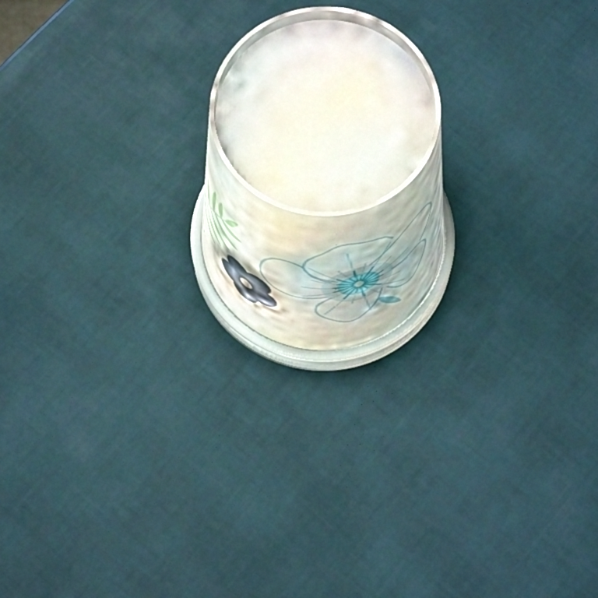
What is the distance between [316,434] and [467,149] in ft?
0.313

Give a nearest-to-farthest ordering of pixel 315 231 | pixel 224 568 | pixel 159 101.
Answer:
1. pixel 315 231
2. pixel 224 568
3. pixel 159 101

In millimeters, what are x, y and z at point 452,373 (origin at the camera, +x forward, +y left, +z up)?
(421, -42, -21)

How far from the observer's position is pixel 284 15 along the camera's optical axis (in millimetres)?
356

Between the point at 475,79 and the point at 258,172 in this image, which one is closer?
the point at 258,172

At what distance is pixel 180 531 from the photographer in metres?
0.408

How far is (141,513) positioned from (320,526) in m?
0.048

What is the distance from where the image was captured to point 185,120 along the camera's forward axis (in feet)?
1.466

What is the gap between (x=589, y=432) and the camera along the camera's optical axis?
0.416m

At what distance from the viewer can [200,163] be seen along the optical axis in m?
0.442

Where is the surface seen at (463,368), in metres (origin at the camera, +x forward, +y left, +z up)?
(0.422, -0.045, -0.019)

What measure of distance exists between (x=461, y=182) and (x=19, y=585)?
167 mm

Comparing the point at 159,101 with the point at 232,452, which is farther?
the point at 159,101

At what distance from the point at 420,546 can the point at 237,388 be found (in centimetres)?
6.6

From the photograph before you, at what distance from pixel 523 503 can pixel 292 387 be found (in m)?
0.070

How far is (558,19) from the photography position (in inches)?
17.97

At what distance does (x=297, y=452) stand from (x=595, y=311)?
0.092 metres

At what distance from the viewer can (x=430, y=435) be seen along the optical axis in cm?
41.6

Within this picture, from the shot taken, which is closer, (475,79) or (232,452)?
(232,452)

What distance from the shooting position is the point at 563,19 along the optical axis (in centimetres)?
45.7

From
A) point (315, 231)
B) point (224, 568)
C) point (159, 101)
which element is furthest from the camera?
point (159, 101)

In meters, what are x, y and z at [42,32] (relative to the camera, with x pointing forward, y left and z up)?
(0.457, 0.077, 0.080)

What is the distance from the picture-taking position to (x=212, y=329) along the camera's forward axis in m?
0.426
